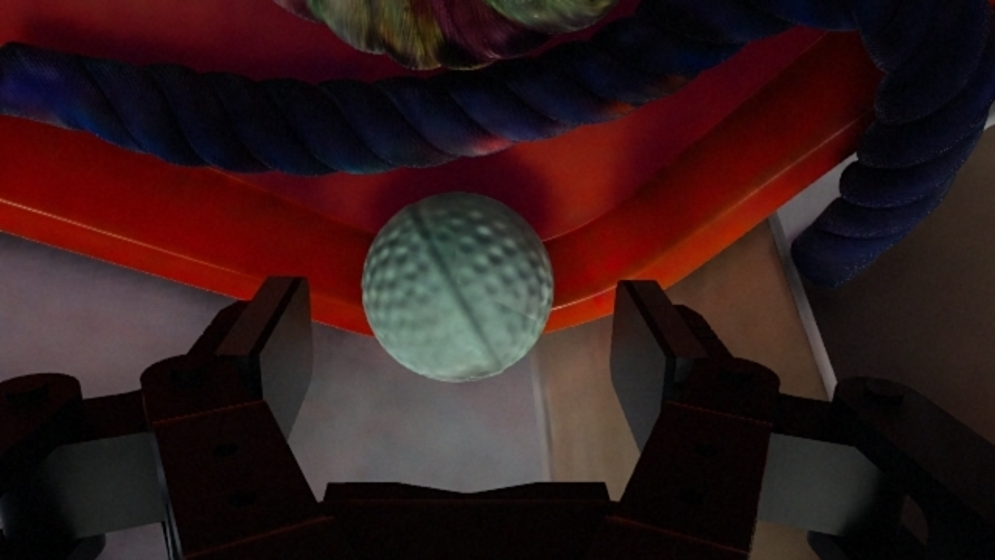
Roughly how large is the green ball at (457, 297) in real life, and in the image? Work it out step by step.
Actual size ~ 3.8 cm
Opposite edges: (457, 191), (457, 382)
Size in pixels = 382 - 191 = 191 px
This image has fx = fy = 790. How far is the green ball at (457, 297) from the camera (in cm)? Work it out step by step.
Depth = focal length * actual size / size in pixels = 790 * 3.8 / 191 = 15.7 cm
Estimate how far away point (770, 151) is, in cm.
15.4
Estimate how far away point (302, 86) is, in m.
0.138
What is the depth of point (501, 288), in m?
0.150
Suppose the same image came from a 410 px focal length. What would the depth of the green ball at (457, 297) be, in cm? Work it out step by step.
Depth = focal length * actual size / size in pixels = 410 * 3.8 / 191 = 8.2 cm
